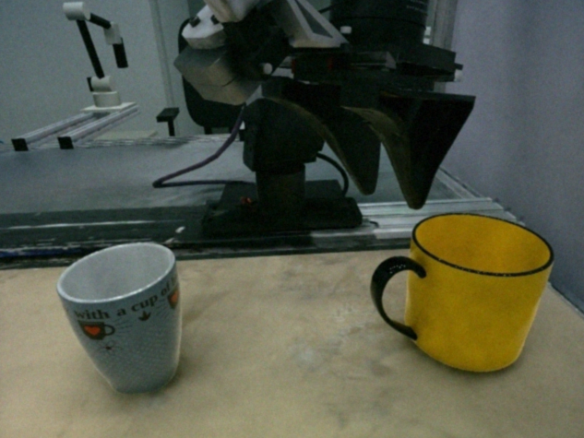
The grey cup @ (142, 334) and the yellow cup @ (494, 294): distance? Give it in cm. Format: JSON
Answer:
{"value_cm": 21.4}
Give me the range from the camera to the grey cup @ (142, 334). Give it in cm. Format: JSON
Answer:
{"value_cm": 22.2}
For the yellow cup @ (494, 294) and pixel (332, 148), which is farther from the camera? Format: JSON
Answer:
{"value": "pixel (332, 148)"}
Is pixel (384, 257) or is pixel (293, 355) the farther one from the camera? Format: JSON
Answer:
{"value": "pixel (384, 257)"}
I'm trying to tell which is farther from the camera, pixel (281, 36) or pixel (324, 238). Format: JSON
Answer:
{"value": "pixel (324, 238)"}
